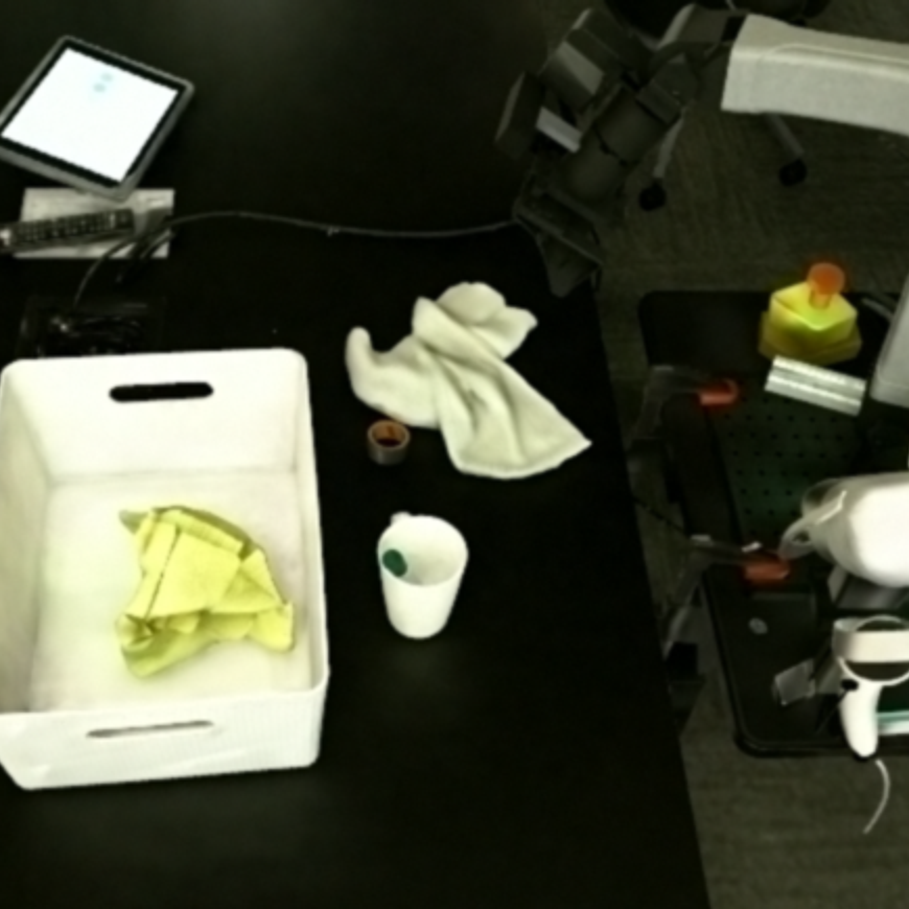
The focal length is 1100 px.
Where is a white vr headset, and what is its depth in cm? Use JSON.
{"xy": [899, 533], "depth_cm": 85.2}
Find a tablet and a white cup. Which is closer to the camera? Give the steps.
Tablet: at (97, 149), depth ≈ 143.6 cm
White cup: at (421, 546), depth ≈ 106.0 cm
Compare the depths: 106.0 < 143.6
Closer: white cup
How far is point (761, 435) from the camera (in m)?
1.18
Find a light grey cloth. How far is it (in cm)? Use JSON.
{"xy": [492, 408], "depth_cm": 122.4}
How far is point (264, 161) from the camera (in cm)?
151.7
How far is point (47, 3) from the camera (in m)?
1.73
